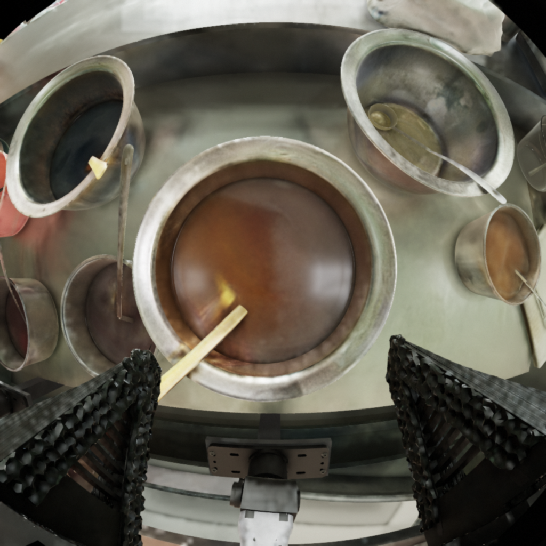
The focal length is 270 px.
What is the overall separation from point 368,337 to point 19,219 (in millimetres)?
648

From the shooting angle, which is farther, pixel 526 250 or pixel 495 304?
pixel 495 304

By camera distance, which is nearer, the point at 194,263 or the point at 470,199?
the point at 194,263

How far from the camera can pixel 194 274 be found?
306 millimetres

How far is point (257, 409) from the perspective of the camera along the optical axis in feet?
1.279

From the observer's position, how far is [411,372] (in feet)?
0.256

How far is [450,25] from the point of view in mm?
206

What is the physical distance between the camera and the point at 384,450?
1.047m

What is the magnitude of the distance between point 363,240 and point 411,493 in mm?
917

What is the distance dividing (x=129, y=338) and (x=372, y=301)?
0.344 metres

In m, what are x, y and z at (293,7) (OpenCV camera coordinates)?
(0.031, -0.403, 0.267)

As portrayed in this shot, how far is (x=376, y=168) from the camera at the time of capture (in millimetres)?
326

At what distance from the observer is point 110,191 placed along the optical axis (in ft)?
1.112

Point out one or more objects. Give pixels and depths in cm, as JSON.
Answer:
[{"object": "ladle", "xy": [123, 198], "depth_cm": 28.1}]

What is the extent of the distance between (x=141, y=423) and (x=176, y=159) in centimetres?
41.9

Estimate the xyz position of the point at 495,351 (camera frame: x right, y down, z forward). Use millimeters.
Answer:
(434, 152, 384)

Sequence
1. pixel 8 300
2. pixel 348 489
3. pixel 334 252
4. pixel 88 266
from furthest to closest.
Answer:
pixel 348 489, pixel 8 300, pixel 88 266, pixel 334 252

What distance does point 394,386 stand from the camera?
89mm
